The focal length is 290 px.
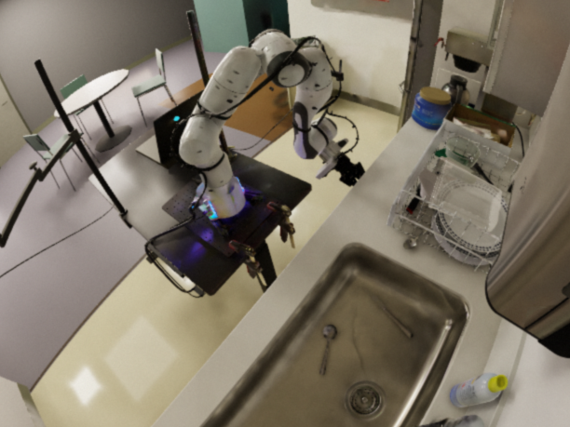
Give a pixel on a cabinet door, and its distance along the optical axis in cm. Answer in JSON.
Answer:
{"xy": [501, 31], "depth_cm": 39.2}

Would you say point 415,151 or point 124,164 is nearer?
point 415,151

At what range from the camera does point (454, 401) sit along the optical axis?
488 millimetres

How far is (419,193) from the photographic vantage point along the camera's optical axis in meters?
0.923

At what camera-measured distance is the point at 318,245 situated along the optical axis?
857 mm

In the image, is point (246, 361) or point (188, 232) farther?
point (188, 232)

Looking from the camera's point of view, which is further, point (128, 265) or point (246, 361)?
point (128, 265)

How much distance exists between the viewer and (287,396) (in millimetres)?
703

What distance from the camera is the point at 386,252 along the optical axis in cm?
81.0

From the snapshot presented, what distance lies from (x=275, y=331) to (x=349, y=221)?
1.348 feet

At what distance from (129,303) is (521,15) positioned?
2.279 metres

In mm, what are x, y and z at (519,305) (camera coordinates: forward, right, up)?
(277, 302, -116)

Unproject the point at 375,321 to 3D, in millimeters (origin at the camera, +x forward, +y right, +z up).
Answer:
(816, 275, -329)

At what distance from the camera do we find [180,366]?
142.8 cm

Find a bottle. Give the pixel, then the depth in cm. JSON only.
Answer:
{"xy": [478, 393], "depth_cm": 39.8}

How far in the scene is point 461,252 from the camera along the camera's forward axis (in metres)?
0.716

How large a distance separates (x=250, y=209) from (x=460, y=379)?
91.0cm

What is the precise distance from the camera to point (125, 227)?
219.6 cm

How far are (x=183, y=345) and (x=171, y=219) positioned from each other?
2.729 feet

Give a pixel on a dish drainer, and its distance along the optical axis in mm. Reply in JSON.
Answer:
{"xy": [392, 215], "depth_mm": 786}
